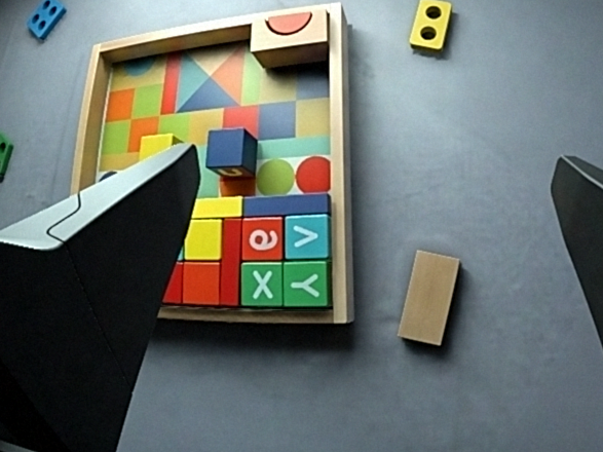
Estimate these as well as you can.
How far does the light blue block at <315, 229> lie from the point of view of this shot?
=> Close to 30.9 cm.
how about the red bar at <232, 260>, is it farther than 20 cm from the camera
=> Yes.
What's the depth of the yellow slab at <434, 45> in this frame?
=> It's about 33.2 cm away.
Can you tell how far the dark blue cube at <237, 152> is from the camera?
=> It's about 33.1 cm away.
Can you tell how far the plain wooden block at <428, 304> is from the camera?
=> 30.4 cm, roughly.
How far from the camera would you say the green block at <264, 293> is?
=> It's 31.3 cm away.
